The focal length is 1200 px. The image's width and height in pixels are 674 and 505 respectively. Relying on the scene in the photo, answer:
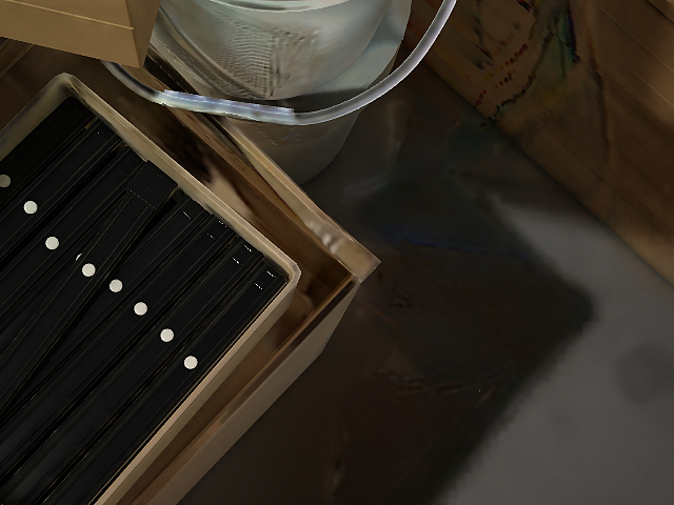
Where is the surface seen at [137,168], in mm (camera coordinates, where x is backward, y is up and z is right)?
(-991, 69, -165)

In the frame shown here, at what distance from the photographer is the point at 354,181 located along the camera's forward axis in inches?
62.48

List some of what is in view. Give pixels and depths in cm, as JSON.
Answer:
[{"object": "long black strip", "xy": [165, 238], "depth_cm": 98.3}]

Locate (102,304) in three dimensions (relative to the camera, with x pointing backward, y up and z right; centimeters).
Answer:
(-96.8, -4.2, -18.9)

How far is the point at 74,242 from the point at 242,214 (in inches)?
6.47

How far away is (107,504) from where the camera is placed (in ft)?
3.079

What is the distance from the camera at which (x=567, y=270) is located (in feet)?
5.201

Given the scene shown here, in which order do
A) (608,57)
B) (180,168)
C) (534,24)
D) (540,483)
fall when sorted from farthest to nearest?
(540,483), (534,24), (608,57), (180,168)

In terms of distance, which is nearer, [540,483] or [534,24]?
[534,24]

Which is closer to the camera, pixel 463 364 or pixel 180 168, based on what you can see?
pixel 180 168

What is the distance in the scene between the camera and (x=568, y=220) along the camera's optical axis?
1.600 m

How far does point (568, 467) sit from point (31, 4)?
3.824 ft

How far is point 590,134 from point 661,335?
1.084 feet

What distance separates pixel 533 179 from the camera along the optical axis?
1.608 meters

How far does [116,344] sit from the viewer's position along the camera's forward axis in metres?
0.958

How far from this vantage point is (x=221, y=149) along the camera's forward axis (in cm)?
111.5

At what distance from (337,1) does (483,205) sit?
2.375 ft

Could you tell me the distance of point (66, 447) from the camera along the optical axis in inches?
36.80
